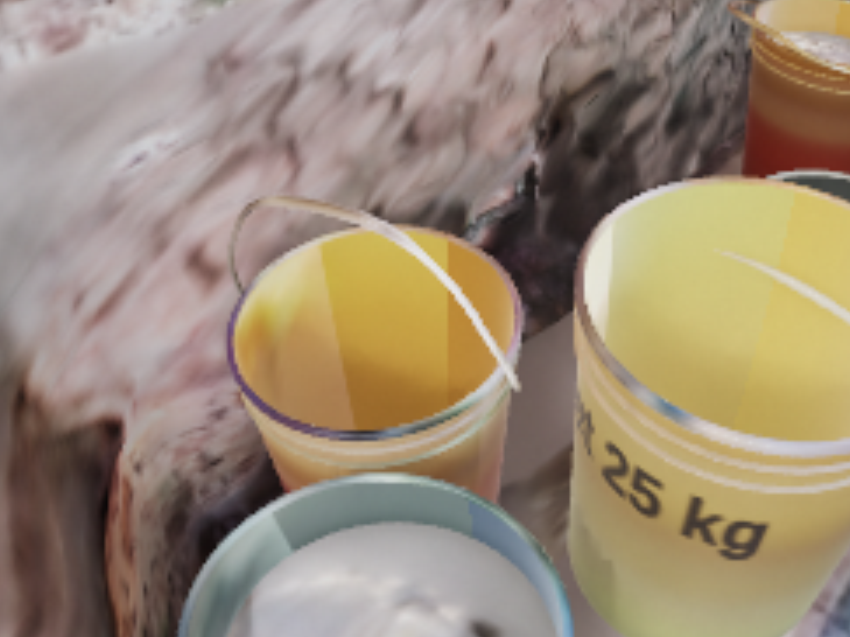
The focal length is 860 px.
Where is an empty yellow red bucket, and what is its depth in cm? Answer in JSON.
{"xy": [390, 376], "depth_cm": 111.8}
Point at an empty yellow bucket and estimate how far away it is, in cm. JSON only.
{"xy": [764, 285], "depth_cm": 82.2}
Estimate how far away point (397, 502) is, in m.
0.738
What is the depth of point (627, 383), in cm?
57.3
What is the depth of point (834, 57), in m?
1.417
